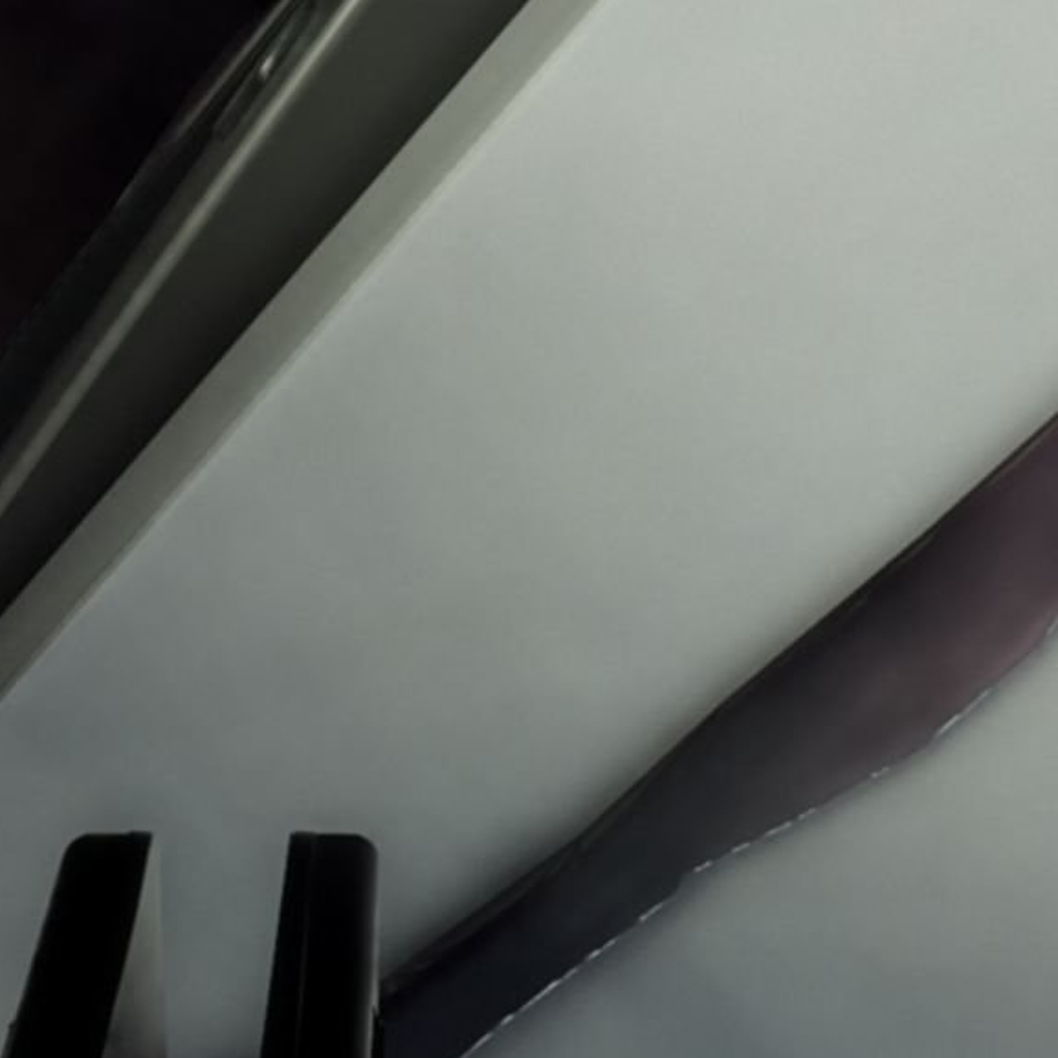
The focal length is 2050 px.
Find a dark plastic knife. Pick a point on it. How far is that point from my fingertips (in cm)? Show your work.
Where the fingertips would meet: pixel (226, 943), depth ≈ 15.2 cm
Dark plastic knife: pixel (1011, 527), depth ≈ 18.8 cm
Forward = object depth − fingertip depth = 18.8 − 15.2 = 3.6 cm
Right of the fingertips ≈ 6.9 cm
Down from the fingertips ≈ -2.6 cm
Straight-line distance = √(forward² + right² + down²) = √(3.6² + 6.9² + (-2.6)²) = 8.2 cm
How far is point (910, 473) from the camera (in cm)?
18.9
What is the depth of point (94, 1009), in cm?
12.5
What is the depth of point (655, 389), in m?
0.188
